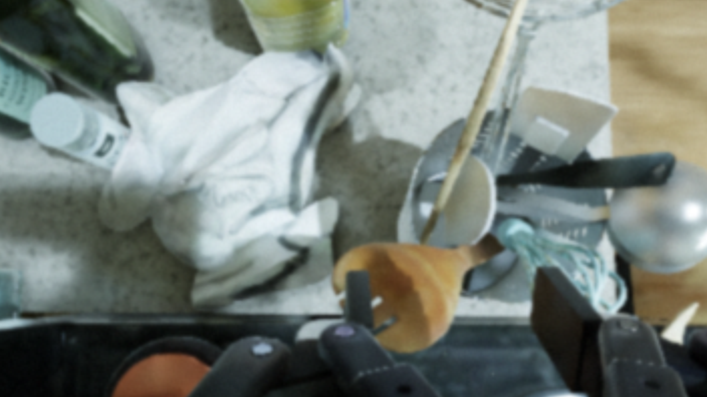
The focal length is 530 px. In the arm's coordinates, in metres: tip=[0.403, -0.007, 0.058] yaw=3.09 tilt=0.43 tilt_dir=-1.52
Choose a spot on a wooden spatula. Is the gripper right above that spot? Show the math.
Wooden spatula: at (487, 83)
Where the gripper would land: (423, 287)
Offset right in the picture: about 0.024 m
Offset up in the picture: about 0.085 m
Picture right, in the arm's axes = (cos(yaw), sin(yaw)) = (cos(3.09), sin(3.09)) = (-0.999, 0.052)
Picture up, in the arm's axes = (-sin(yaw), cos(yaw)) = (-0.052, -0.999)
Move = offset right * picture right + offset up * picture up = 0.024 * (-0.999, 0.052) + 0.085 * (-0.052, -0.999) = (-0.028, -0.084) m
Goal = tip + move = (0.403, -0.007) + (-0.028, -0.084) = (0.375, -0.091) m
Distance to move = sqrt((-0.028)^2 + (-0.084)^2) = 0.089 m
Lined up (within 0.02 m)? 0.089 >= 0.02, so no
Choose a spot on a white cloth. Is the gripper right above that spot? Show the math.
White cloth: at (252, 165)
Where the gripper would land: (423, 287)
Offset right in the picture: about -0.129 m
Offset up in the picture: about 0.102 m
Picture right, in the arm's axes = (cos(yaw), sin(yaw)) = (cos(3.09), sin(3.09)) = (-0.999, 0.052)
Picture up, in the arm's axes = (-sin(yaw), cos(yaw)) = (-0.052, -0.999)
Move = offset right * picture right + offset up * picture up = -0.129 * (-0.999, 0.052) + 0.102 * (-0.052, -0.999) = (0.124, -0.109) m
Goal = tip + move = (0.403, -0.007) + (0.124, -0.109) = (0.527, -0.116) m
Distance to move = sqrt(0.124^2 + (-0.109)^2) = 0.165 m
Lined up (within 0.02 m)? 0.165 >= 0.02, so no
